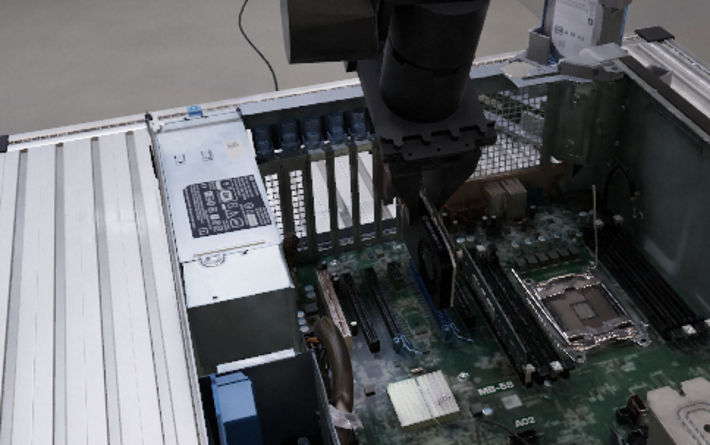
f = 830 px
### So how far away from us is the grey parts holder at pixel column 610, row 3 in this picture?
roughly 90.7 centimetres

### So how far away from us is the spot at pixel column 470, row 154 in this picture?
roughly 56.0 centimetres

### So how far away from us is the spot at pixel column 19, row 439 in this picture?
roughly 63.6 centimetres

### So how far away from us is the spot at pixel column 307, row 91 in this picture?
roughly 106.6 centimetres

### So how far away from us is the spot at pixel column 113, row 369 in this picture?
roughly 69.8 centimetres

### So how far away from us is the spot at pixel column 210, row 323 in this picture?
roughly 50.1 centimetres

